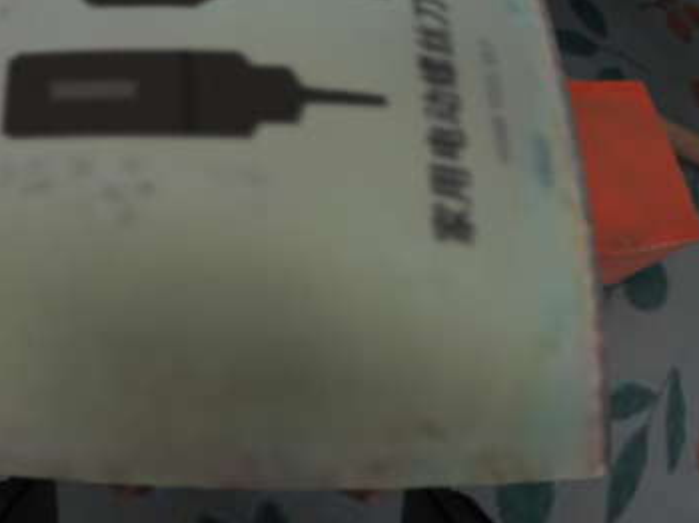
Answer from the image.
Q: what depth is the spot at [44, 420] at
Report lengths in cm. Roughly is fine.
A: 10 centimetres
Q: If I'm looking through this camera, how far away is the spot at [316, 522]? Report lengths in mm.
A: 219 millimetres
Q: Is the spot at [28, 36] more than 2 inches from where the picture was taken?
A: Yes
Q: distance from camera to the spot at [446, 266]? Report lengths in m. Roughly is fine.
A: 0.13 metres
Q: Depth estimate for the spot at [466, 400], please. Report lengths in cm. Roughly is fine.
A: 12 centimetres
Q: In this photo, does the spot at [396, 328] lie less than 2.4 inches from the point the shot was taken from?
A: No
